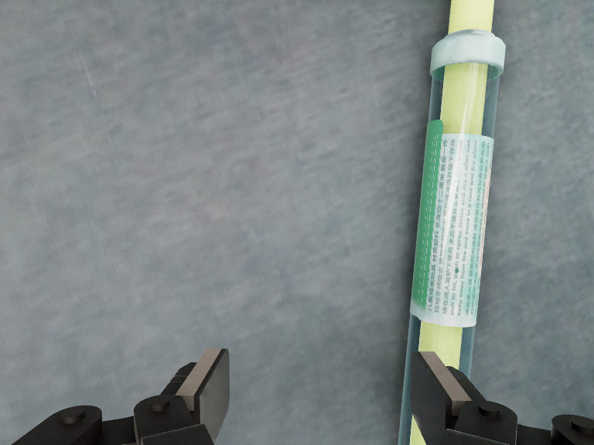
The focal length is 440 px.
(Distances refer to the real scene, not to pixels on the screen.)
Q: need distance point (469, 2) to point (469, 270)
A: 11.4 cm
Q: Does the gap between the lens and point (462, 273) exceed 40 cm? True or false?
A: false
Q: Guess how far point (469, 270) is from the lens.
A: 18.3 cm
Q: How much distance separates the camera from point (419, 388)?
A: 13.7 cm
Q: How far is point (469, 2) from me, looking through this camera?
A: 18.5 cm
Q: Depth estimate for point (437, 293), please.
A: 18.4 cm
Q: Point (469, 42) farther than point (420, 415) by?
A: 4.3 cm
